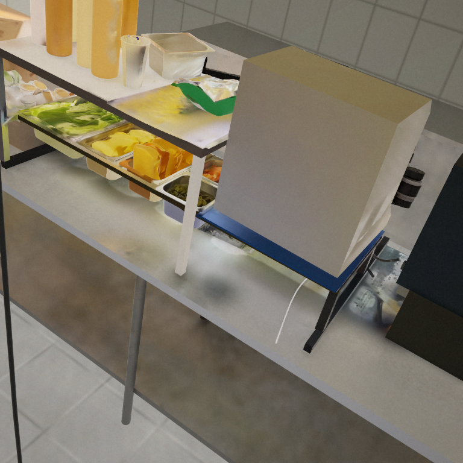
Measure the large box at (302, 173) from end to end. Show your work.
Actual size ≈ 52.8 cm
Edge pixels: (276, 243), (344, 65)
Apparent size = √((344 − 276)² + (243 − 65)²) = 191 px
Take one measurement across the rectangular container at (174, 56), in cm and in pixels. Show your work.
Actual size ≈ 20.1 cm
Edge pixels: (148, 57), (206, 55)
Apparent size = √((206 − 148)² + (57 − 55)²) = 58 px
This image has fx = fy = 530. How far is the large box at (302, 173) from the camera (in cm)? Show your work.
Depth = focal length × actual size / apparent size = 530 × 52.8 / 191 = 146.5 cm
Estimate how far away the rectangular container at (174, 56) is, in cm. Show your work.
Depth = focal length × actual size / apparent size = 530 × 20.1 / 58 = 183.7 cm
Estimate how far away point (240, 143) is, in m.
1.481
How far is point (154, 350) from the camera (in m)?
2.311
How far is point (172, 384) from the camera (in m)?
2.187
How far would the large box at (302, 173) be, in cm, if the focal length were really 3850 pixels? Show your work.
Depth = focal length × actual size / apparent size = 3850 × 52.8 / 191 = 1064.3 cm
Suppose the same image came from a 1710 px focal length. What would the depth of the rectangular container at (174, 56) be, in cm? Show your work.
Depth = focal length × actual size / apparent size = 1710 × 20.1 / 58 = 592.6 cm
